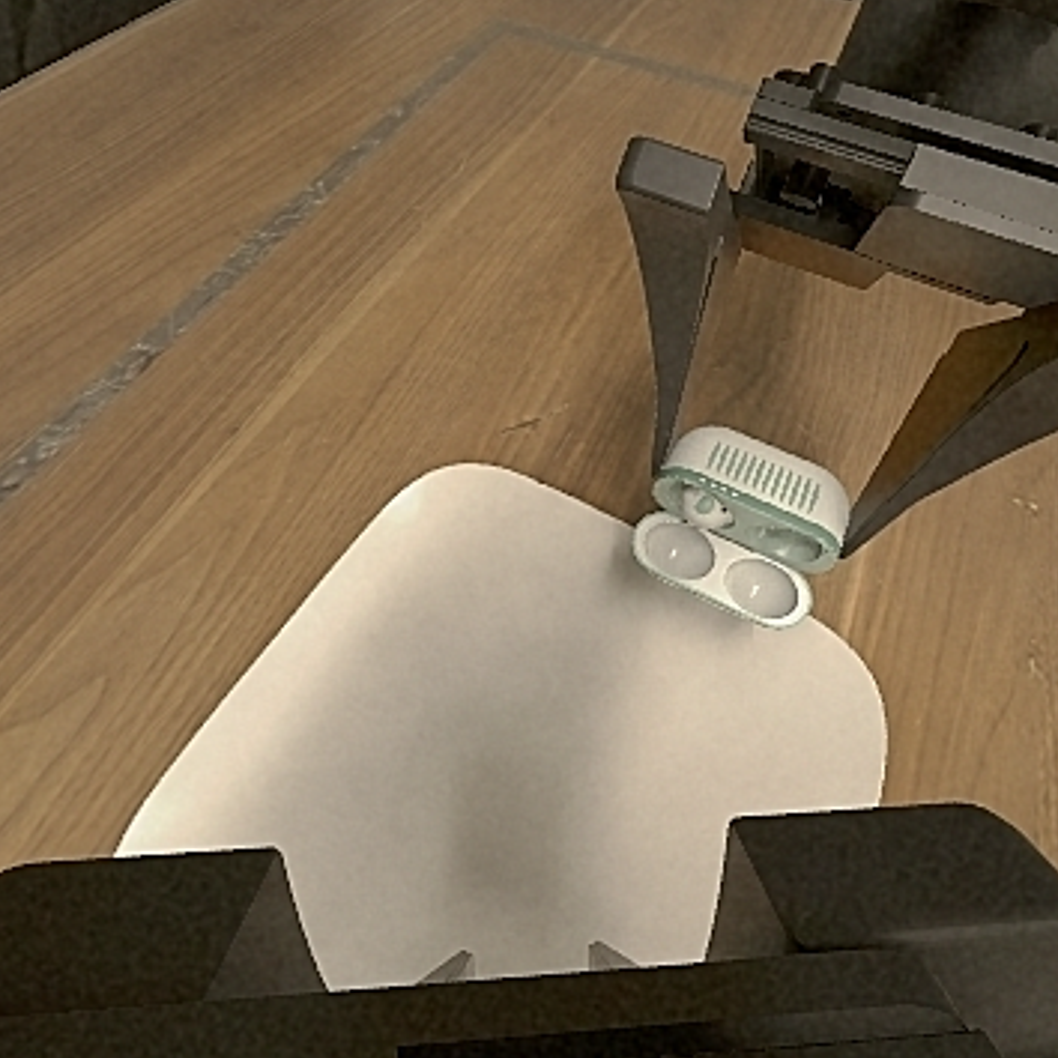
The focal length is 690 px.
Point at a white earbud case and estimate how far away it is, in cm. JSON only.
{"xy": [787, 524], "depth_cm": 20.7}
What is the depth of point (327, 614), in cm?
26.3
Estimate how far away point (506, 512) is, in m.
0.290
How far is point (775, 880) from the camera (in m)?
0.043
